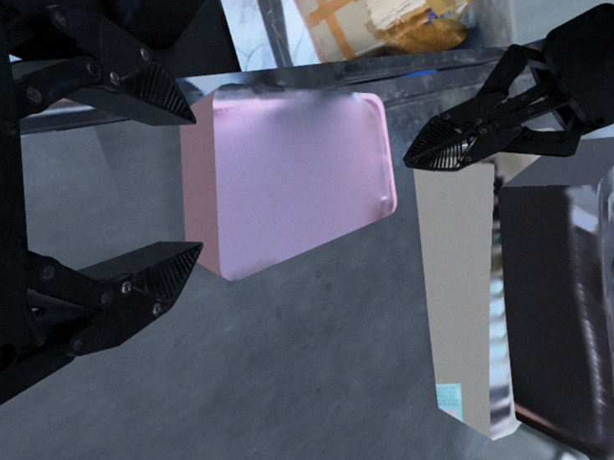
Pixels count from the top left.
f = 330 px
What lateral offset separates the dark grey box at <559, 312> from the gripper's fingertips? Answer in mm. Tell me briefly. Should be 326 mm to the right.
Lateral offset direction of the beige box at <450, 212> relative to the TCP: left or right? Tell me briefly. Right, that's it.
Tell me how much farther the gripper must advance to line up with the dark grey box at <559, 312>. Answer in mm. Tell me briefly. About 178 mm, forward only.
Approach-axis distance from fingertips to the beige box at <450, 212>, please. Answer in mm. Tell me briefly. About 224 mm, forward only.
how far is the hand from the pink box at <195, 133> at the finger tips
Answer in mm. Tell me briefly. roughly 45 mm
How far is the spot at pixel <502, 85> laterally from where the fingertips are? Answer in mm. Tell me briefly. Approximately 226 mm to the right.
how far left-right is the spot at pixel <278, 90> relative to the hand
Answer in mm. Tell me briefly. About 51 mm to the right, I think.
